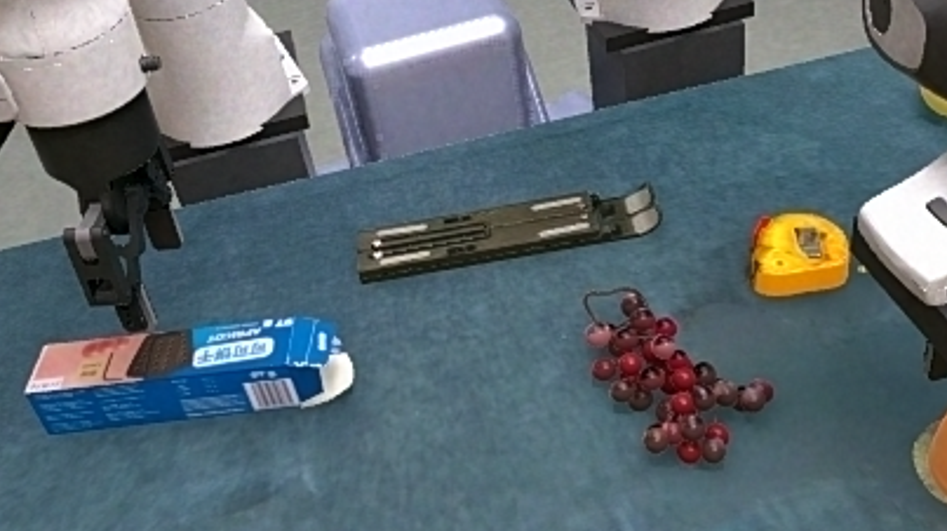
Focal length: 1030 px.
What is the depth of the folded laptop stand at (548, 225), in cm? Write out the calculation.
True size ≈ 26.1 cm
Edge pixels: (357, 258), (660, 206)
Apparent size = √((660 − 357)² + (258 − 206)²) = 307 px
Depth = focal length × true size / apparent size = 1030 × 26.1 / 307 = 87.6 cm
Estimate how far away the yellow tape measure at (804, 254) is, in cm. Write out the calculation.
True size ≈ 7.0 cm
Edge pixels: (752, 254), (847, 254)
Apparent size = 847 − 752 = 95 px
Depth = focal length × true size / apparent size = 1030 × 7.0 / 95 = 75.9 cm
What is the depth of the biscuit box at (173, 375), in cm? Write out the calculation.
True size ≈ 24.0 cm
Edge pixels: (24, 392), (347, 356)
Apparent size = √((347 − 24)² + (392 − 356)²) = 325 px
Depth = focal length × true size / apparent size = 1030 × 24.0 / 325 = 76.1 cm
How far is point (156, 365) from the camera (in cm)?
76.3
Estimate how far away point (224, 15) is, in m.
1.015
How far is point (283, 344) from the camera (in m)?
0.760
